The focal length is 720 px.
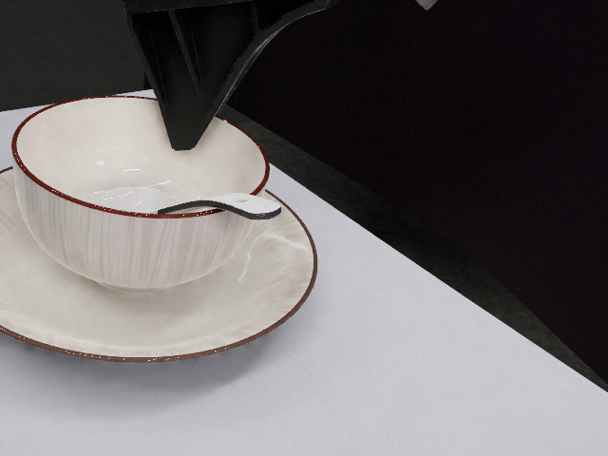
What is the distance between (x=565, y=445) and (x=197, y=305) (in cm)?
18.5

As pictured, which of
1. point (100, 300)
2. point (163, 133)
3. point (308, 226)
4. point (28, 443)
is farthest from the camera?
point (308, 226)

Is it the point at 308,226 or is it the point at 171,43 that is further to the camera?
the point at 308,226

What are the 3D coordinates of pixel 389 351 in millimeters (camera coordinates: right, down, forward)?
(43, 62, 364)

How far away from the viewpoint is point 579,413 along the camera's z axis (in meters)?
0.351

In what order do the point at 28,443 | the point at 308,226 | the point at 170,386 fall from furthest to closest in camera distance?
the point at 308,226 → the point at 170,386 → the point at 28,443

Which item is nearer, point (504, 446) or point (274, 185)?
point (504, 446)

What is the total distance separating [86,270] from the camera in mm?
307

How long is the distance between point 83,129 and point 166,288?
9.2cm

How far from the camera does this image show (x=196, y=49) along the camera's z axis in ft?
1.169

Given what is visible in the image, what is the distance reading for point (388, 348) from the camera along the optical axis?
1.201 feet

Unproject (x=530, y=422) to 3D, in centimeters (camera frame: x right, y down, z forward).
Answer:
(10.6, 9.1, 33.9)

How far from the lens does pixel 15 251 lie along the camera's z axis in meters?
0.360

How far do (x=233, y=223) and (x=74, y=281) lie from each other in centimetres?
9.7

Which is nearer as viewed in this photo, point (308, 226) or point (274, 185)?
point (308, 226)

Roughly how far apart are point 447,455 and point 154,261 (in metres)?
0.150

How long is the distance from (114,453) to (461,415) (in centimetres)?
15.6

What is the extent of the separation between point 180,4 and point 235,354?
0.537 feet

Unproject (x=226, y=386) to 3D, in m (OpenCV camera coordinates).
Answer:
(-0.035, 0.071, 0.323)

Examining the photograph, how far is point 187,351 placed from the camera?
0.294 m

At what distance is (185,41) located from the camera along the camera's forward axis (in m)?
0.346

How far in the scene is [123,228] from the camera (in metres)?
0.288

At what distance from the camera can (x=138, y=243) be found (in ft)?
0.962
